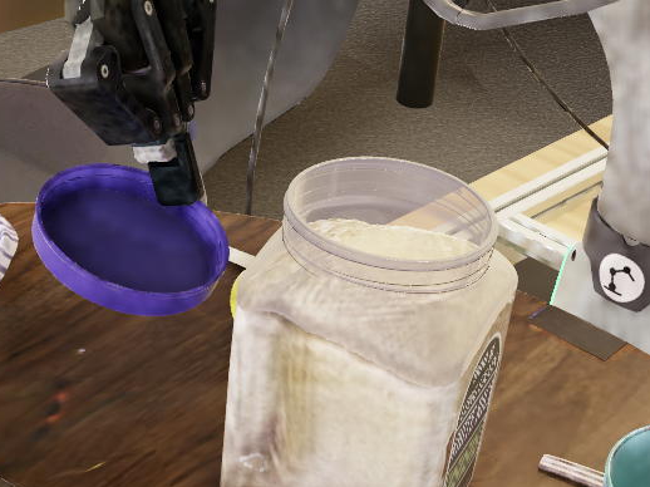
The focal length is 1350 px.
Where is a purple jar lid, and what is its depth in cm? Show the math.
Pixel: (134, 241)
Edge pixels: (39, 192), (214, 289)
Span in the image = √((214 − 39)² + (289 − 192)²) = 200 px
True span ≈ 9.5 cm
Distance = focal length × true span ÷ span in the image = 1350 × 9.5 ÷ 200 = 64.1 cm
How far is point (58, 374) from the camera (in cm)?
69.1
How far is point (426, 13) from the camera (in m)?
1.493
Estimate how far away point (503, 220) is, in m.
1.305
